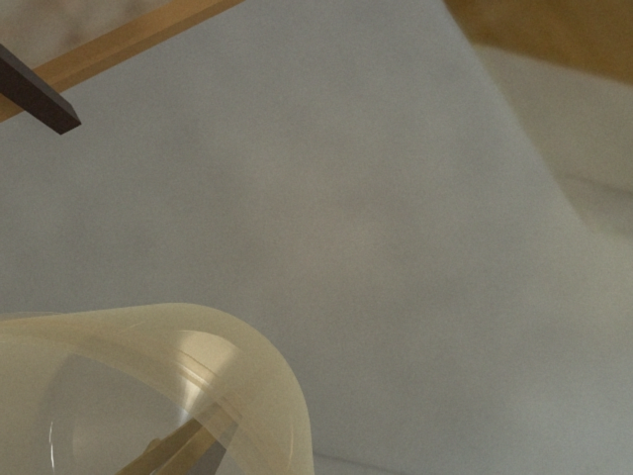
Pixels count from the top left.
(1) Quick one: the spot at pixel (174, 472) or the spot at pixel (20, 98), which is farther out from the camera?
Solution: the spot at pixel (20, 98)
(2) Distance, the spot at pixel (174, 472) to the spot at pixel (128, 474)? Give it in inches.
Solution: 0.5 in
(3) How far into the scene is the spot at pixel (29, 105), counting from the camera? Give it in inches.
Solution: 27.3 in
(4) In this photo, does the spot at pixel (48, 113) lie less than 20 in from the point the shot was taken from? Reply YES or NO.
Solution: NO
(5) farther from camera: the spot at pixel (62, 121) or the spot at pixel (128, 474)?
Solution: the spot at pixel (62, 121)
